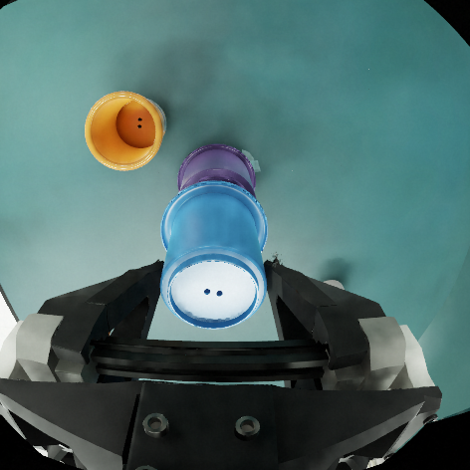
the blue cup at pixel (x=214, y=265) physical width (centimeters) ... 4.8
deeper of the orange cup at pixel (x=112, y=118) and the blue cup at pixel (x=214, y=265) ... orange cup
